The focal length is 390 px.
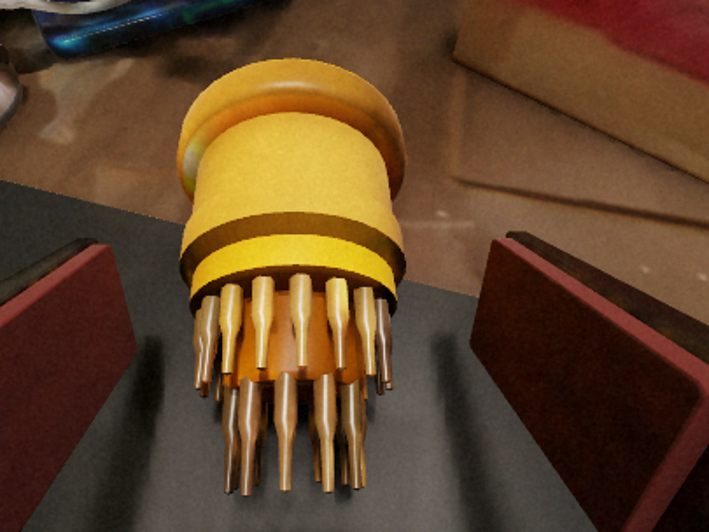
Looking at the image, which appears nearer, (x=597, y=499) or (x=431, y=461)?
(x=597, y=499)

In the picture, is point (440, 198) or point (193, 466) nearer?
point (193, 466)

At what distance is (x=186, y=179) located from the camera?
0.09 m

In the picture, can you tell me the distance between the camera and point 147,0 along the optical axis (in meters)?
0.17

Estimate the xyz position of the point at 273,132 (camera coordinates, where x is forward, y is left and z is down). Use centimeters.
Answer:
(7.5, 1.6, -2.5)

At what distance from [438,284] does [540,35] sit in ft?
0.34

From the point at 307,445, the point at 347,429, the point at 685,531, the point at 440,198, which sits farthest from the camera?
the point at 440,198

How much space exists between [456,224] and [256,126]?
7.8 centimetres

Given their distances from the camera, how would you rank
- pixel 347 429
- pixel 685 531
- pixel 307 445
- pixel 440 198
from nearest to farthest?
pixel 685 531 < pixel 347 429 < pixel 307 445 < pixel 440 198

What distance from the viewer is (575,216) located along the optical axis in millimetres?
141

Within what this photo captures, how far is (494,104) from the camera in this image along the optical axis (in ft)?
0.56

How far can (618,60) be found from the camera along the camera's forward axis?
14.8 cm

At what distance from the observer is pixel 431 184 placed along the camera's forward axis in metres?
0.14

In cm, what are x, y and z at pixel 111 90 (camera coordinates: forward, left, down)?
(15.2, 10.1, -7.1)

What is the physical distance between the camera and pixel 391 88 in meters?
0.17

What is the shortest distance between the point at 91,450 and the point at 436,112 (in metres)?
0.16

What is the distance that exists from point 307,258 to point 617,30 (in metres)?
0.14

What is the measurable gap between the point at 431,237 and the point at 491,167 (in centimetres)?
4.0

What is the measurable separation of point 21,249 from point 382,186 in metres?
0.11

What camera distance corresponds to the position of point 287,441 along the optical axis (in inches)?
2.25

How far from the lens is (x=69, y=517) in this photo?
72mm

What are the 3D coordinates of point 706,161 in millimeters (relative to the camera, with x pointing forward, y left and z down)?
(151, -115, -33)

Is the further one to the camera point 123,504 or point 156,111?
point 156,111
